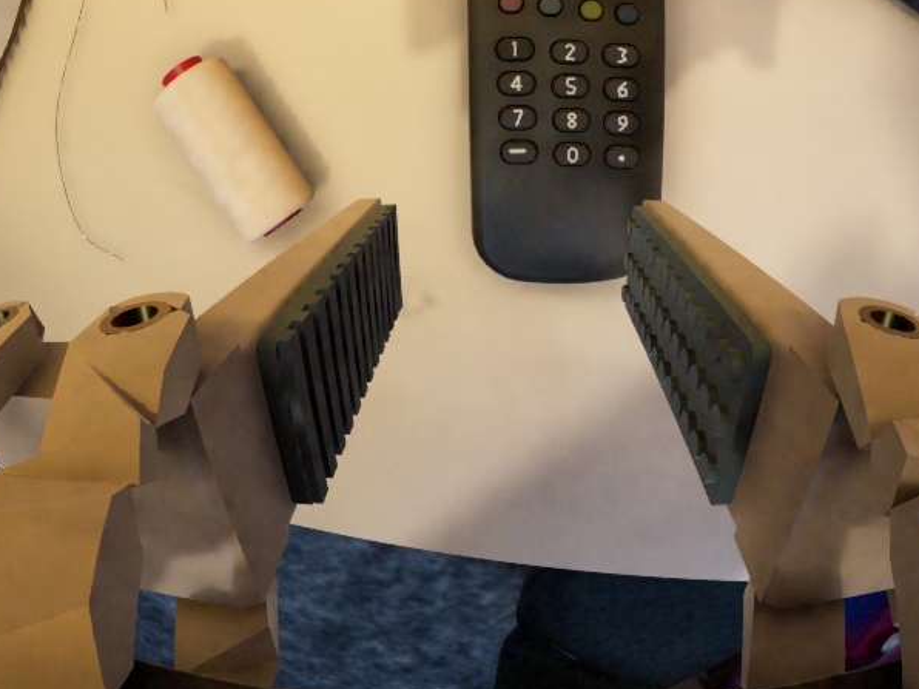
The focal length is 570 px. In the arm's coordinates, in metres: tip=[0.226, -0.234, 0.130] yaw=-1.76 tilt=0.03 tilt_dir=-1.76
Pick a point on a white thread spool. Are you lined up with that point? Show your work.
White thread spool: at (219, 157)
Spot straight below the gripper: (503, 192)
Offset right in the picture ~ -0.078 m
Offset up in the picture ~ 0.015 m
Picture right, in the arm's axes = (cos(yaw), sin(yaw)) = (cos(-1.76), sin(-1.76)) = (-0.188, -0.982)
Picture up, in the arm's axes = (-sin(yaw), cos(yaw)) = (0.982, -0.188)
Move = offset right * picture right + offset up * picture up = -0.078 * (-0.188, -0.982) + 0.015 * (0.982, -0.188) = (0.029, 0.074) m
Target = tip + move = (0.226, -0.234) + (0.029, 0.074) = (0.255, -0.160) m
Distance to move = sqrt(0.029**2 + 0.074**2) = 0.079 m
Lined up (within 0.02 m)? 0.079 >= 0.02, so no
